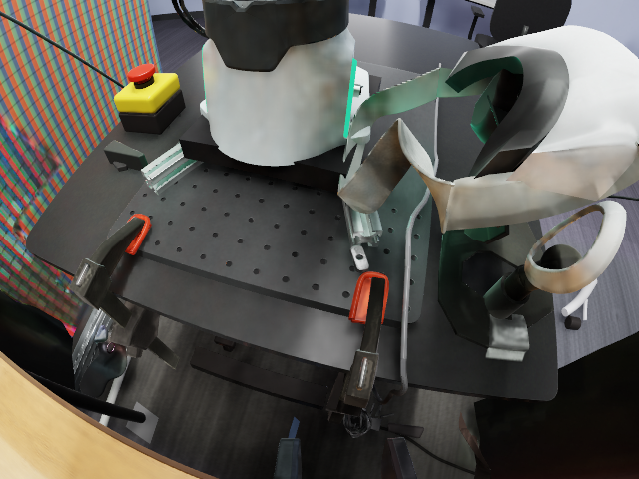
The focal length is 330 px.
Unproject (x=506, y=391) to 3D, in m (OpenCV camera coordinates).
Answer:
(0.159, 0.130, 0.225)

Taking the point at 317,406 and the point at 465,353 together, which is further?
the point at 317,406

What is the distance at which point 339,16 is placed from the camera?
20.2cm

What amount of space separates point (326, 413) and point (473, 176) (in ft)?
3.270

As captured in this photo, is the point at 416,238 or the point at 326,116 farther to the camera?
the point at 416,238

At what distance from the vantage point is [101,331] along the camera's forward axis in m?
0.964

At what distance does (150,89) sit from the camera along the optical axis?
0.359m

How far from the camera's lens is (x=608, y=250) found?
0.413 ft

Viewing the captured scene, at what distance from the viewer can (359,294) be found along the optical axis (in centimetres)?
25.2

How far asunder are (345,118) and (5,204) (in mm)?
847

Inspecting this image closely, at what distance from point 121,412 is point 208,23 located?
39.07 inches

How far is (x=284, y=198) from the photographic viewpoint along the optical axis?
0.319 meters

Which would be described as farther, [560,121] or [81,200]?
[81,200]

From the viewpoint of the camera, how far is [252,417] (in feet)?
3.034

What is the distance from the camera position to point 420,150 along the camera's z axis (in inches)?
7.40

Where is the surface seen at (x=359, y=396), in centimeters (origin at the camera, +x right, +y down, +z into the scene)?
(2.5, 9.8, 18.6)

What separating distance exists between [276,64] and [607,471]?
0.835m
